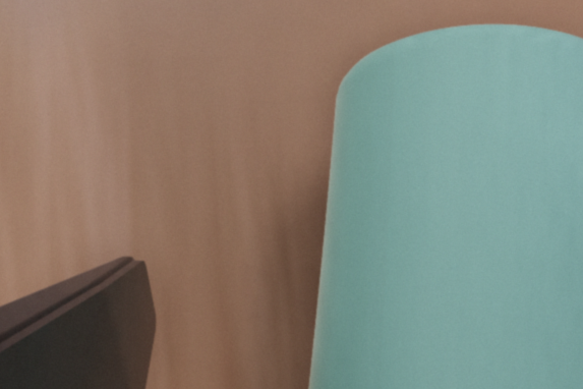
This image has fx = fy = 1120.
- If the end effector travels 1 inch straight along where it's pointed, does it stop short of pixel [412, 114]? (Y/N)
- N
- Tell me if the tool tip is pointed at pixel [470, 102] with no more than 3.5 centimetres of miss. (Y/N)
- Y
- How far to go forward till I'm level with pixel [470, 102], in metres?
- 0.015 metres or so.
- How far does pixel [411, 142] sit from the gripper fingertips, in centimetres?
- That's about 1.7 centimetres.
